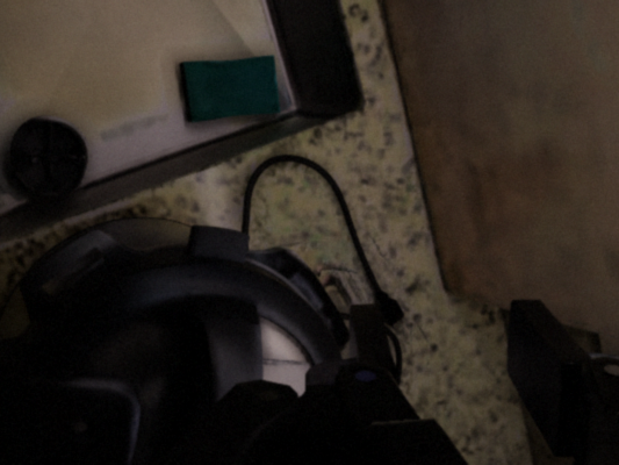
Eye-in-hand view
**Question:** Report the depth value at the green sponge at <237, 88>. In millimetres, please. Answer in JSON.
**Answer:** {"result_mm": 760}

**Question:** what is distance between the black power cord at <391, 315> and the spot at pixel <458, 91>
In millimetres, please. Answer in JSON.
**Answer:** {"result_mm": 255}

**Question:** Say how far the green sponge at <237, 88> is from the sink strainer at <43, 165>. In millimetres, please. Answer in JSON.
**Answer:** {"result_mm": 233}

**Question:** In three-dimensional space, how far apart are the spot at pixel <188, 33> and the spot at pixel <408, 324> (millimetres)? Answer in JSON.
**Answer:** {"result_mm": 427}

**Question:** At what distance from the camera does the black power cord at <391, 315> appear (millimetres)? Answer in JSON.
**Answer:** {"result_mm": 726}

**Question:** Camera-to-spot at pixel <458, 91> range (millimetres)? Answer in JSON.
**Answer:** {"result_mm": 638}

